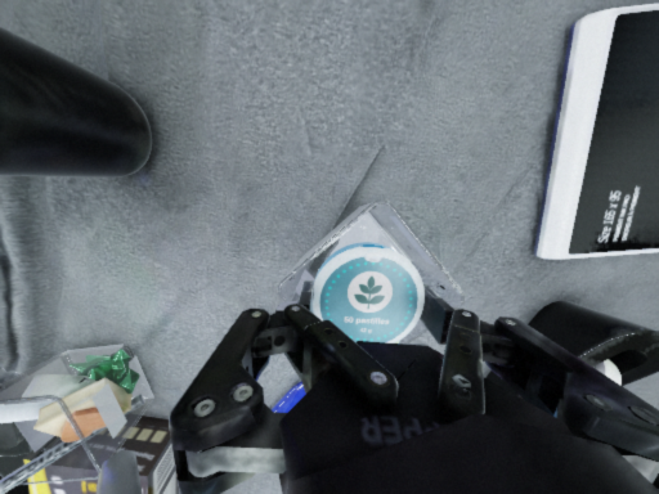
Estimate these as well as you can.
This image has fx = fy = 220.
[request] Which is further off, the spot at pixel (385, 391) or the transparent container at pixel (107, 396)?
(a) the spot at pixel (385, 391)
(b) the transparent container at pixel (107, 396)
[reply] (b) the transparent container at pixel (107, 396)
[request] How far away does the spot at pixel (179, 102) sit from the point where this was shot?
(a) 11.6cm
(b) 19.5cm
[reply] (b) 19.5cm
[request] Give me the depth of the spot at pixel (555, 215).
(a) 9.8cm
(b) 42.4cm
(c) 88.5cm
(d) 20.3cm
[reply] (d) 20.3cm
[request] Can you measure the transparent container at pixel (107, 396) to the spot at pixel (561, 187)?
(a) 47.7cm
(b) 94.7cm
[reply] (a) 47.7cm
[request] How far is the spot at pixel (561, 187) from where the picture was taken?
(a) 28.6cm
(b) 19.7cm
[reply] (b) 19.7cm
[request] I need the actual distance from the spot at pixel (385, 391) to the spot at pixel (555, 215), not the on-screen one.
(a) 14.6cm
(b) 25.0cm
[reply] (b) 25.0cm
[request] Quick one: depth of the spot at pixel (327, 323)?
(a) 9.3cm
(b) 1.6cm
(c) 2.9cm
(d) 5.2cm
[reply] (a) 9.3cm
